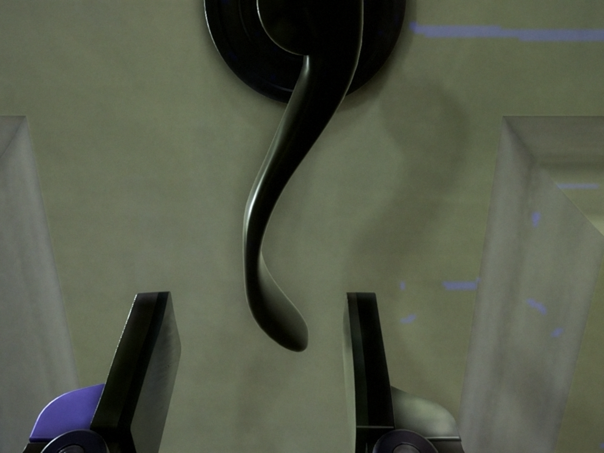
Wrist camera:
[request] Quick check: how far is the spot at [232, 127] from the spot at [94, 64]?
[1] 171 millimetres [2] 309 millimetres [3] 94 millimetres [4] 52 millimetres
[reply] 4
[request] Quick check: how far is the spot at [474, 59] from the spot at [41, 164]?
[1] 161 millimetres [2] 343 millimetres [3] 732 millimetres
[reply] 1
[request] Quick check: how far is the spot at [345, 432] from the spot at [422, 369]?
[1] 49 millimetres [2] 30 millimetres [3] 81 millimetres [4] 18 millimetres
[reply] 1
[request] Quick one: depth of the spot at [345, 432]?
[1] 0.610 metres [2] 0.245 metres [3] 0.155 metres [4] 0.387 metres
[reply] 2
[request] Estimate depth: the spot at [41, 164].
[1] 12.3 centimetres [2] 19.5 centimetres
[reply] 2
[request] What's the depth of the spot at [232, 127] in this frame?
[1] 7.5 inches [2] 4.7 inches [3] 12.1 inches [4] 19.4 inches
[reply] 1
